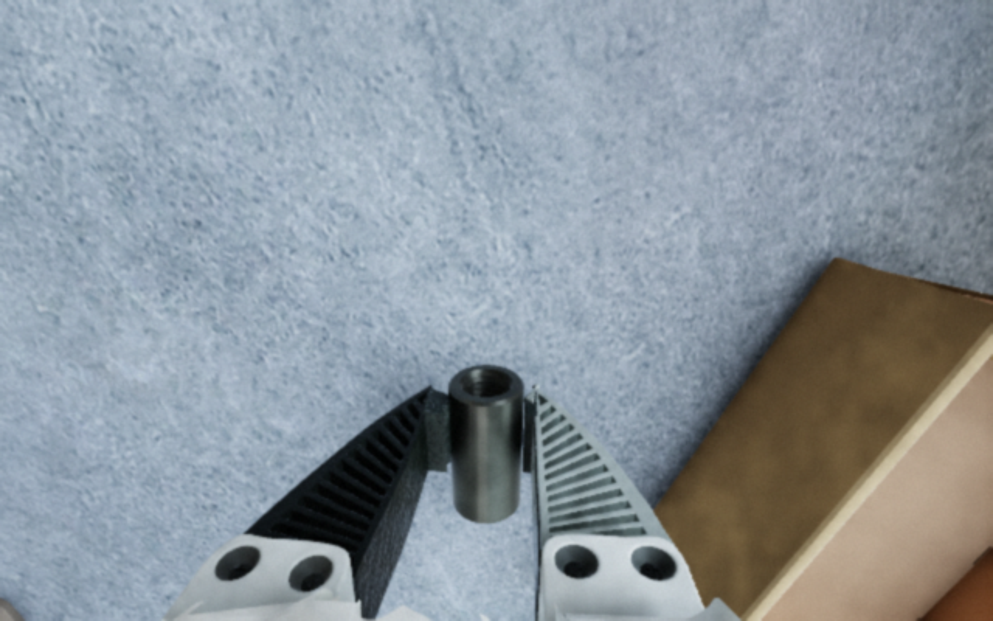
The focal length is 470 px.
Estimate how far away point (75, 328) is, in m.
0.137
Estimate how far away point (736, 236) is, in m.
0.142
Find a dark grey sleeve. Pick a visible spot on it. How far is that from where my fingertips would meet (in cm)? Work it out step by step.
Where the fingertips would meet: pixel (513, 407), depth ≈ 12.3 cm
Dark grey sleeve: pixel (475, 449), depth ≈ 10.8 cm
Ahead = object depth - fingertip depth = 10.8 - 12.3 = -1.5 cm
Right of the fingertips ≈ -0.9 cm
Down from the fingertips ≈ 0.7 cm
Distance = √(ahead² + right² + down²) = √((-1.5)² + (-0.9)² + 0.7²) = 1.9 cm
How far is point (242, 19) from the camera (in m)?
0.115
